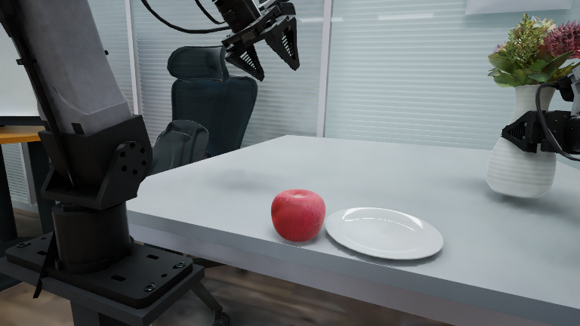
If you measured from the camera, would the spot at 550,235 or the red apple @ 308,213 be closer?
The red apple @ 308,213
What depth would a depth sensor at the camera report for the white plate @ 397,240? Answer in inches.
Approx. 15.4 inches
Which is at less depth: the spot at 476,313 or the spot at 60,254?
The spot at 60,254
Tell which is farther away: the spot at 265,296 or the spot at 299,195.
The spot at 265,296
